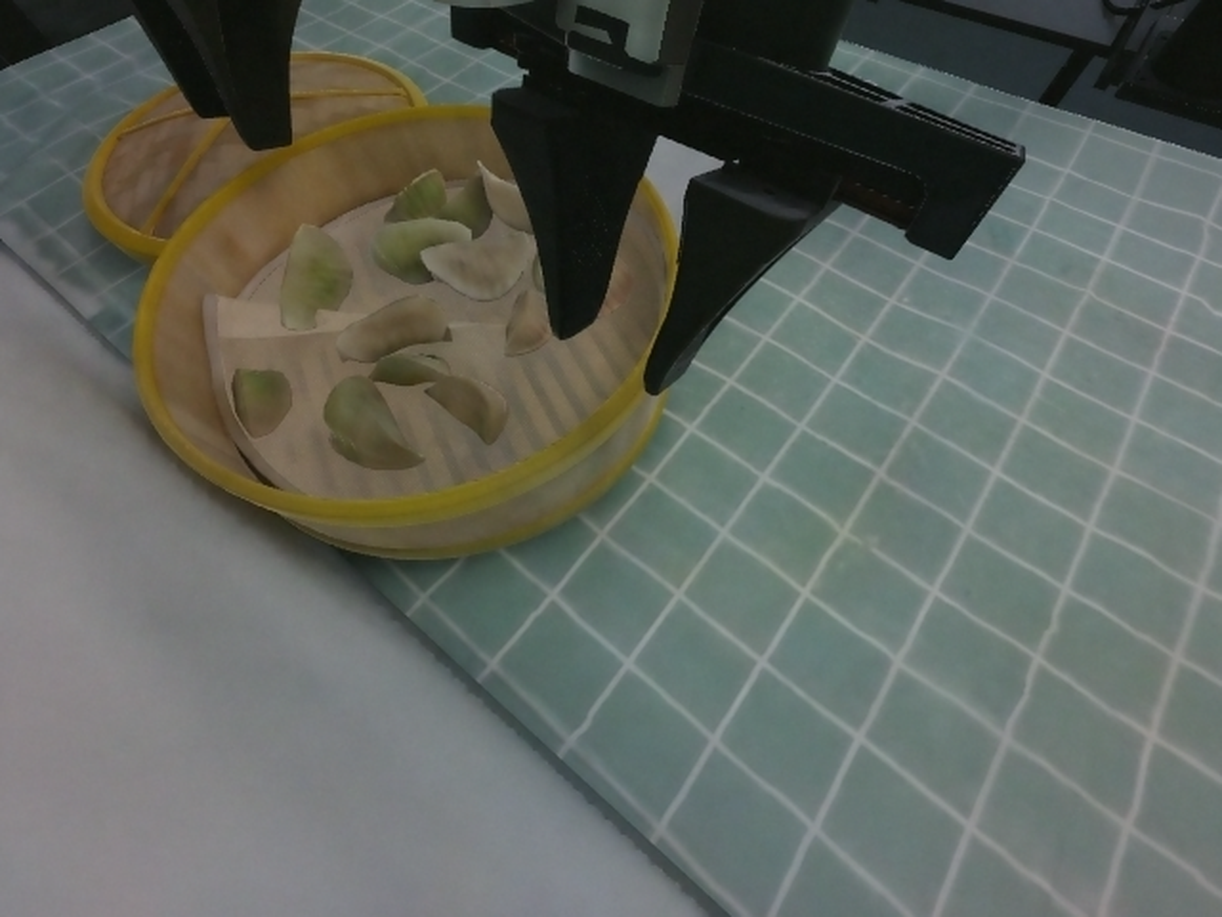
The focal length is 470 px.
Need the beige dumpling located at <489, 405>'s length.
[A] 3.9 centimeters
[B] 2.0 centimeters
A
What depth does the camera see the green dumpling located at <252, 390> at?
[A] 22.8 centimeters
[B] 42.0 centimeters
A
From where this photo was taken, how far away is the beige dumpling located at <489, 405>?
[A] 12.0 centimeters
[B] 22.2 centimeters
B
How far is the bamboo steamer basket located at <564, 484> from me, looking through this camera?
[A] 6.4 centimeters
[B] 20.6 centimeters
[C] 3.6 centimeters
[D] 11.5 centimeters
B
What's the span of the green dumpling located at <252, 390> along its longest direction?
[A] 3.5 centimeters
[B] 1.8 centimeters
A
